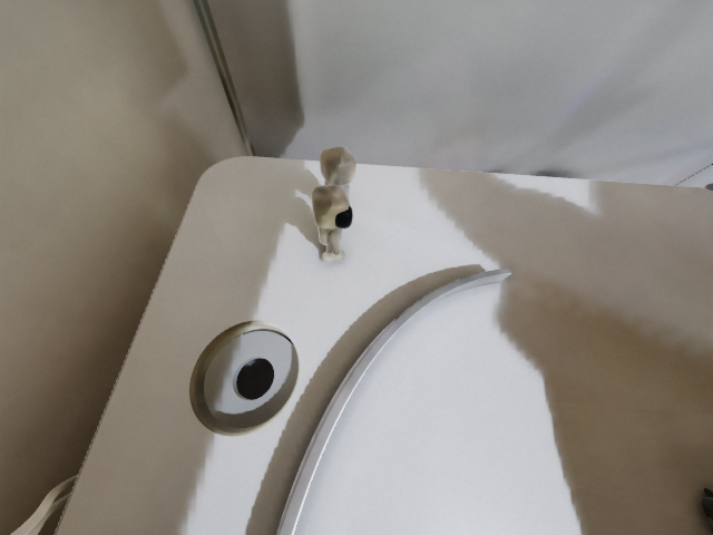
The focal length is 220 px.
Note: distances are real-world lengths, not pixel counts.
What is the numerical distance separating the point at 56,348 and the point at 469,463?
0.256m

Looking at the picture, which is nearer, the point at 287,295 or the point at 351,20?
the point at 287,295

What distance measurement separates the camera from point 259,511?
117mm

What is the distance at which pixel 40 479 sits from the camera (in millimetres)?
119

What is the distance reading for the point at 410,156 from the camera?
0.469 meters

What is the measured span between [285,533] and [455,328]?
15.5 centimetres

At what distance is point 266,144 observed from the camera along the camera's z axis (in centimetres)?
42.6

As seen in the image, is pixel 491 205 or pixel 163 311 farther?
pixel 491 205

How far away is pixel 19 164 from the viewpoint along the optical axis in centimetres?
11.1

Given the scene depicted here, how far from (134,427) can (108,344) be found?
0.220 ft

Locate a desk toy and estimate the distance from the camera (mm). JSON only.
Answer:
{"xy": [338, 210], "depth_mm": 140}

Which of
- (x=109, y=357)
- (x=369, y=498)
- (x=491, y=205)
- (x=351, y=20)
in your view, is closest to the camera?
(x=369, y=498)

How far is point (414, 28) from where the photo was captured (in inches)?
11.70

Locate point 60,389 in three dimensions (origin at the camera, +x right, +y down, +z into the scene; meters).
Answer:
(-0.173, 0.071, 0.128)

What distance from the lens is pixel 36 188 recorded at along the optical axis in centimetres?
11.7

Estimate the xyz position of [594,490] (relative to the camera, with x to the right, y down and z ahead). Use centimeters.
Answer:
(15.1, 14.2, 13.9)

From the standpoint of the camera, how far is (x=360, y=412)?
0.143m

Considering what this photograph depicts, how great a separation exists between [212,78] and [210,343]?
0.354 meters
